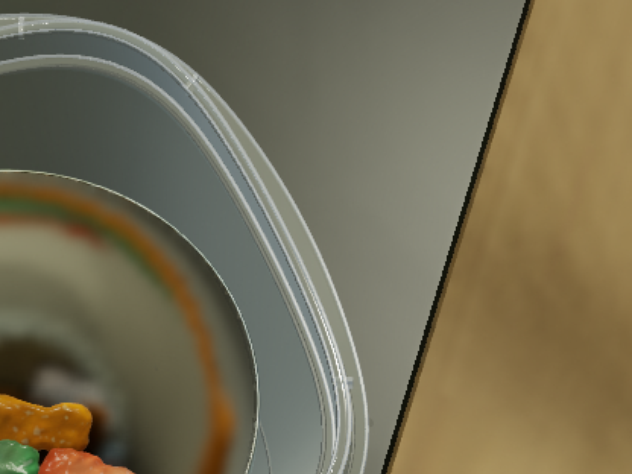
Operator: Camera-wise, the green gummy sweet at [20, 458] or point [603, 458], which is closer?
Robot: the green gummy sweet at [20, 458]
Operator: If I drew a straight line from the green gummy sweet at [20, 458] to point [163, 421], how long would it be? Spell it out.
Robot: thirty-seven millimetres
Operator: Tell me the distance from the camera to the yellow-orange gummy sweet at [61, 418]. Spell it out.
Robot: eight hundred five millimetres
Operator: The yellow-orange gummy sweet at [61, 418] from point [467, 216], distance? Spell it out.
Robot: one hundred twenty-five millimetres
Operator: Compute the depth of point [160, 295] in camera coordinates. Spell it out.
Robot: seven hundred ninety-six millimetres
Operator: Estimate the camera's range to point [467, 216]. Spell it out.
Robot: eight hundred fifty-six millimetres
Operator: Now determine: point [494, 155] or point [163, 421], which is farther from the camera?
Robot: point [494, 155]
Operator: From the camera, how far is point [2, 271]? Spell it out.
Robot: eight hundred six millimetres
